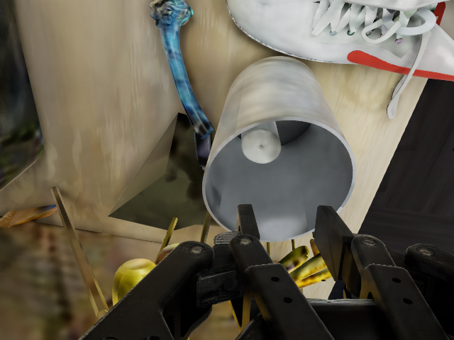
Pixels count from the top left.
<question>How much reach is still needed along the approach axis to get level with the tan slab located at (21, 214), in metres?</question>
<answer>0.252 metres.</answer>
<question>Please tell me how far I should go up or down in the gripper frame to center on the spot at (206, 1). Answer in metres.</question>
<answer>Up by 0.131 metres.</answer>
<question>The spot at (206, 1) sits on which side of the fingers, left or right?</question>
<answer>Left.</answer>
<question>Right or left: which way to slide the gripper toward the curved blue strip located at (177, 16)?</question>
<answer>Left.</answer>
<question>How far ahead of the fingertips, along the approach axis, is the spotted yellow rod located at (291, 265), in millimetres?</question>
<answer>81 millimetres.</answer>
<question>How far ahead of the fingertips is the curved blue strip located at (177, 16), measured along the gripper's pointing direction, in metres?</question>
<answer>0.153 metres.</answer>
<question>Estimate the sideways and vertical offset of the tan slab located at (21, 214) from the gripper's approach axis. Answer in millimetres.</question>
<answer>Left by 293 millimetres, down by 112 millimetres.</answer>
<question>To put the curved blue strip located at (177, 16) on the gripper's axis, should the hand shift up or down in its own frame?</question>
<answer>Up.</answer>
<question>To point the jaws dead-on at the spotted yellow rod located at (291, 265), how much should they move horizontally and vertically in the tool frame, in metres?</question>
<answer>Right by 0.029 metres, down by 0.083 metres.</answer>
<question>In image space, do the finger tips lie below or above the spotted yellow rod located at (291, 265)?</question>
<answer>Above.</answer>
